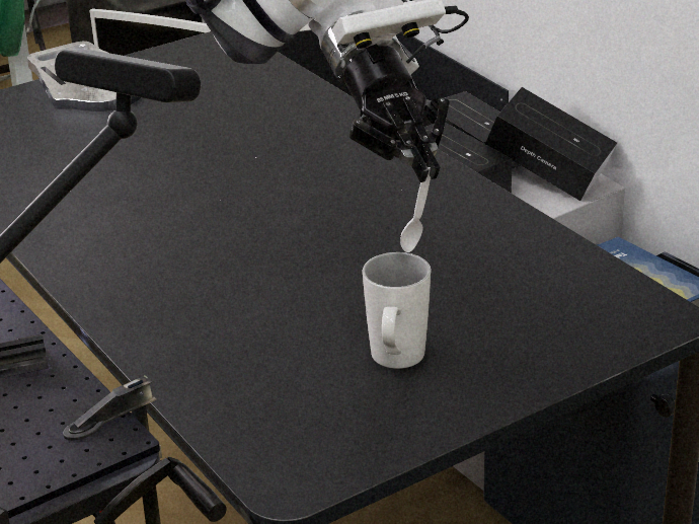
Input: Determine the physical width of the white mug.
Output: 0.08 m
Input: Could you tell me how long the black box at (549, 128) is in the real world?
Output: 0.21 m
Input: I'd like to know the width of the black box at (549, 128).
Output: 0.12 m
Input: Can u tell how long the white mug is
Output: 0.15 m
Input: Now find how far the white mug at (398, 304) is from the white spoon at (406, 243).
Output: 0.08 m
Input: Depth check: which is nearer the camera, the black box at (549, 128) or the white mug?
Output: the white mug
